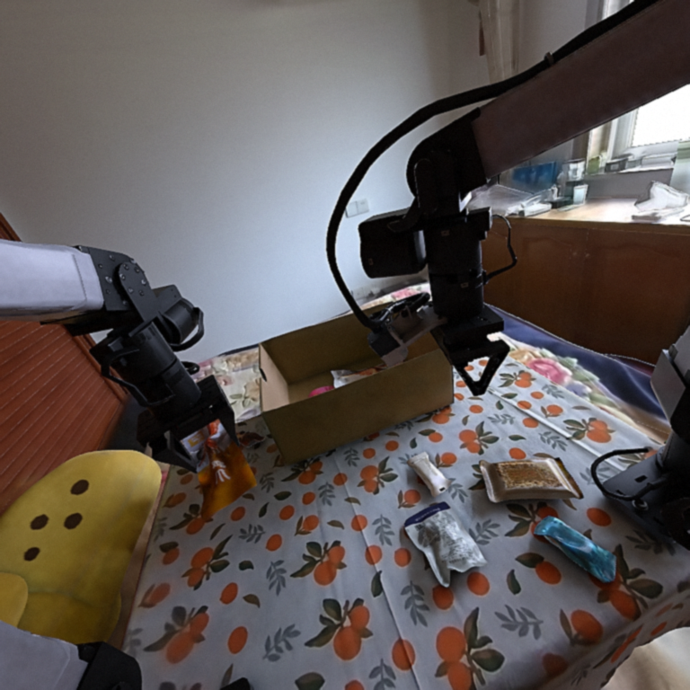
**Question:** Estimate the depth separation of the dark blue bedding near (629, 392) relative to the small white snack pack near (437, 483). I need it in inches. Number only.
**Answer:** 15.6

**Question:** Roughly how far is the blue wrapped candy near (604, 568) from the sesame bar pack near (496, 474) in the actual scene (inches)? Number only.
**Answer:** 4.9

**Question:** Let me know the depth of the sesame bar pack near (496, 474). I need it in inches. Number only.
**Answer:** 15.7

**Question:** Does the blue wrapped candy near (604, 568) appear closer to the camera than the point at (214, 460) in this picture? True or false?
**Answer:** True

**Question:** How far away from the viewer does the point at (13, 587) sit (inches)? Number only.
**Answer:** 18.3

